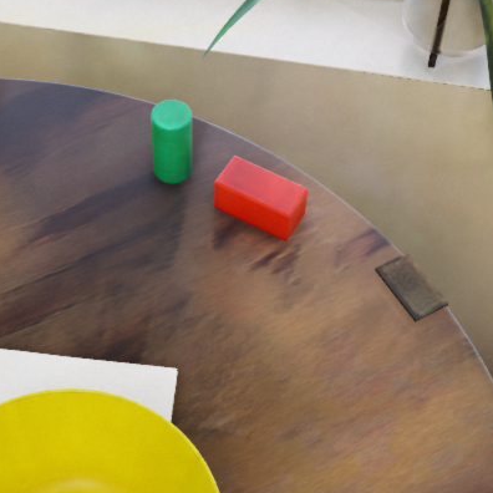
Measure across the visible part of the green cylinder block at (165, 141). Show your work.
Physical span ≈ 2.8 cm
Opposite edges: (151, 141), (191, 141)
Span in the image = 191 - 151 = 40 px
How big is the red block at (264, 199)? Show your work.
Physical span ≈ 6.6 cm
Opposite edges: (217, 177), (302, 217)
Span in the image = √((302 - 217)² + (217 - 177)²) = 94 px
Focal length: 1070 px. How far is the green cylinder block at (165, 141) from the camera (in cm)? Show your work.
Depth = focal length · physical span / span in the image = 1070 · 2.8 / 40 = 74.9 cm
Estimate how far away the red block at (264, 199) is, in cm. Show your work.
Depth = focal length · physical span / span in the image = 1070 · 6.6 / 94 = 75.1 cm
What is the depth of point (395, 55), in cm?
114.8
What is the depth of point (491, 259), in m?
1.359
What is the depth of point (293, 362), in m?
0.690
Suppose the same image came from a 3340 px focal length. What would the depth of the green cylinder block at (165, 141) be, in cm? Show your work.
Depth = focal length · physical span / span in the image = 3340 · 2.8 / 40 = 233.8 cm
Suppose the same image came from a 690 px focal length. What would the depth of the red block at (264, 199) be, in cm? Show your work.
Depth = focal length · physical span / span in the image = 690 · 6.6 / 94 = 48.4 cm
